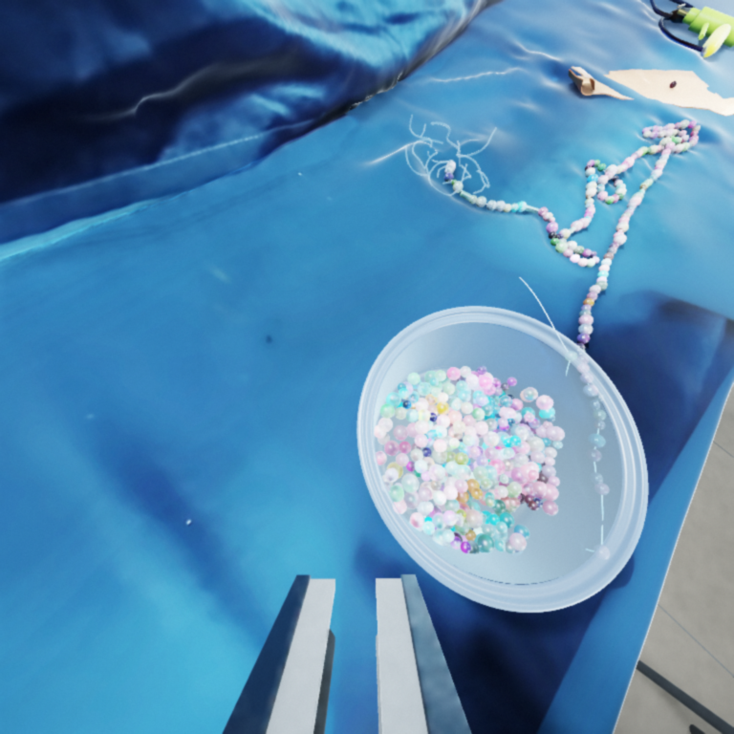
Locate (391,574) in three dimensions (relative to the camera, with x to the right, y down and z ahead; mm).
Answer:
(14, 118, 169)

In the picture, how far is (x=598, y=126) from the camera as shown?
380 mm

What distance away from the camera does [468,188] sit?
1.027ft

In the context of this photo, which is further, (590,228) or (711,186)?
(711,186)

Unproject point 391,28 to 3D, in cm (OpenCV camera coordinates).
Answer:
(2.8, -38.9, 34.0)

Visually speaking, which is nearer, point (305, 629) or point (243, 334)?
point (305, 629)

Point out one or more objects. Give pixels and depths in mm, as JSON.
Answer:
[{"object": "tan strip", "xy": [695, 92], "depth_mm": 437}, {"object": "glue gun", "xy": [723, 28], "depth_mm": 494}, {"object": "bead string", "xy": [584, 317], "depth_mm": 246}]

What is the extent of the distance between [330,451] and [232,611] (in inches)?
3.70

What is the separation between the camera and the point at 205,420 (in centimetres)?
19.6

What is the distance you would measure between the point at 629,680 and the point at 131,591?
272mm

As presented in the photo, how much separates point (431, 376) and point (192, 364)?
16.9cm

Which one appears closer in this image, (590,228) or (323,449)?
(323,449)

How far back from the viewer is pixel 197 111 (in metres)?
0.26

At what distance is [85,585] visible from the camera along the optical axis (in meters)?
0.16

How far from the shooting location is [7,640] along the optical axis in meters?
0.15

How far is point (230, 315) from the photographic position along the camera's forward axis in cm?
23.0

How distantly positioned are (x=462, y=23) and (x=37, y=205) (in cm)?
59.0

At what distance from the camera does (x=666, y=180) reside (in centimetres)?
34.6
